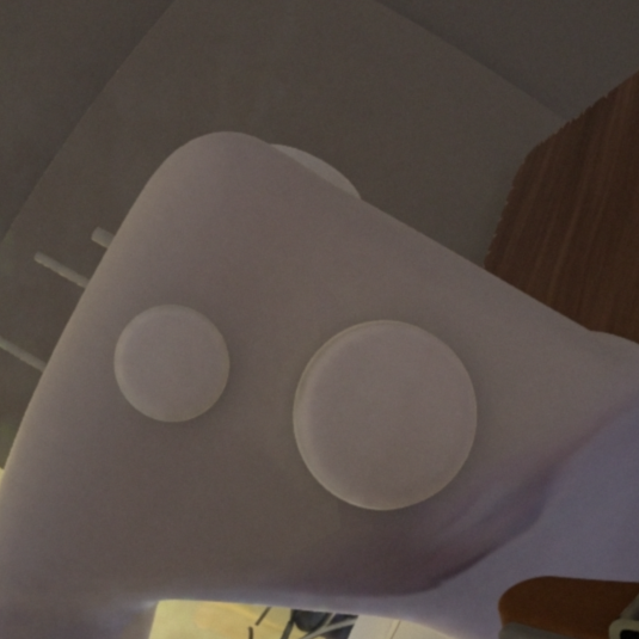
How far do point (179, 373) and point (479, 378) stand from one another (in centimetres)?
10.5

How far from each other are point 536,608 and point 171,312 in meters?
0.131

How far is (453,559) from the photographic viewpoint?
192 mm

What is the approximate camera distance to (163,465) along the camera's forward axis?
174 mm

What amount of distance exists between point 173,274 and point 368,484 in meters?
0.091

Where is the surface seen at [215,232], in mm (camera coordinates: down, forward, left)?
(-28, 186, 34)

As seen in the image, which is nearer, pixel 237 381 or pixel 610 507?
pixel 237 381

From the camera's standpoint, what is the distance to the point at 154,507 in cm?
17.2

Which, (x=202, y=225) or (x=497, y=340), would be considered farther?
(x=497, y=340)

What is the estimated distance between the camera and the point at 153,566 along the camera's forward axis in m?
0.170

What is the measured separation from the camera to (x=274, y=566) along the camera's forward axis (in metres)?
0.178

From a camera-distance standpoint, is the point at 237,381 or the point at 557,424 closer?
the point at 237,381

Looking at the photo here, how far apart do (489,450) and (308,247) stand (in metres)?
0.097

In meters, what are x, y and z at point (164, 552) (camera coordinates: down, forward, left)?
(0.074, 0.171, 0.051)

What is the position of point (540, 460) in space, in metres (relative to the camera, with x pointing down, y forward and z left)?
(0.054, 0.204, -0.083)

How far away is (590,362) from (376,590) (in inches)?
4.78

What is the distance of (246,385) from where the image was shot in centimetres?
18.5

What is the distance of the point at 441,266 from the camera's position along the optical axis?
0.207 meters

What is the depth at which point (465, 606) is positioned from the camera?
19.2cm

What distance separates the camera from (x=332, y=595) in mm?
184

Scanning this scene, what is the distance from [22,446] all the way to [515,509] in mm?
176
